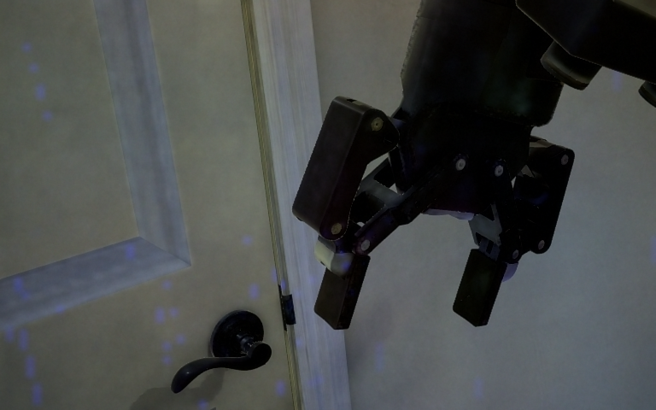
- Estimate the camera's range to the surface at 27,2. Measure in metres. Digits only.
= 0.593
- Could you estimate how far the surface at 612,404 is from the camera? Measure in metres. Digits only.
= 1.353
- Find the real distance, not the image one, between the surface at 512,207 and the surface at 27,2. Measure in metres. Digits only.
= 0.451
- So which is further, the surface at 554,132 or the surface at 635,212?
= surface at 635,212
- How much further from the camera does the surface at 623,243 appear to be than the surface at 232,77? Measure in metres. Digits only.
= 0.536
